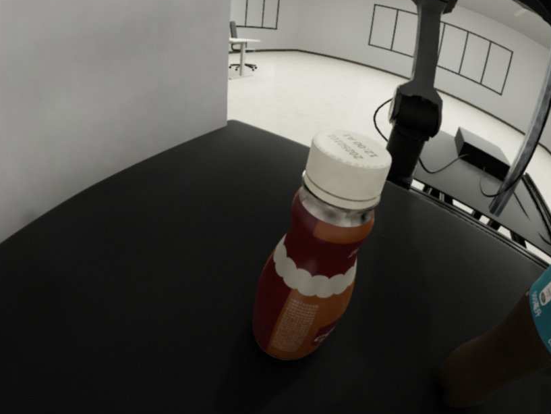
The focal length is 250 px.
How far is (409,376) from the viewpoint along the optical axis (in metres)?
0.166

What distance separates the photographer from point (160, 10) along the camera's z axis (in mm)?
259

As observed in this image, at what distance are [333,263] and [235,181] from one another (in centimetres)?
26.7

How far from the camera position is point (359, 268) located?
0.848 feet

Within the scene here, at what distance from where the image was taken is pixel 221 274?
23.4 centimetres

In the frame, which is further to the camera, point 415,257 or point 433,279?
point 415,257

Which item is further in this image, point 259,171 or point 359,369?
point 259,171

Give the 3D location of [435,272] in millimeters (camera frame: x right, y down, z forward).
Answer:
(195, 81, 260)

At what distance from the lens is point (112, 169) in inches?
12.96

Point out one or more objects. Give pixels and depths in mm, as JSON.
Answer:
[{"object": "orange brown coffee bottle", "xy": [356, 163], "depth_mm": 80}, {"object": "cola", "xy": [476, 369], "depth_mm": 118}]

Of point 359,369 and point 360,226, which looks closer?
point 360,226

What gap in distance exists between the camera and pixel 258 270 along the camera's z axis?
244 millimetres

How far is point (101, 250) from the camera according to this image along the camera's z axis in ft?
0.750

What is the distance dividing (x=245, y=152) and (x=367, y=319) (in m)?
0.320

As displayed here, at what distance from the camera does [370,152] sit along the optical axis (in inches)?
3.48

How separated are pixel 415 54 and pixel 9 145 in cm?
65.4

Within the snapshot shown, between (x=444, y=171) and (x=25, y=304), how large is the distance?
0.900 m

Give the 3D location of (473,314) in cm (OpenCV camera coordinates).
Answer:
(23.0, 12.5, 21.3)
